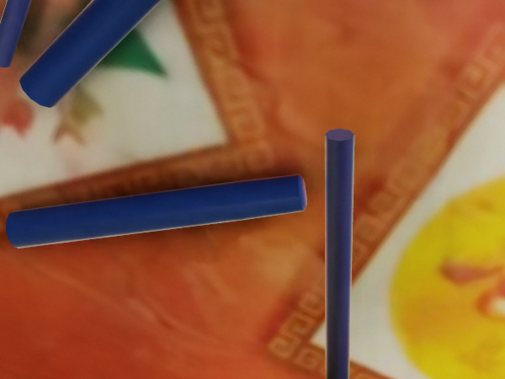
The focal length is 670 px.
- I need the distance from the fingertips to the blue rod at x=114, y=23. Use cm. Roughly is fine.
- 7 cm
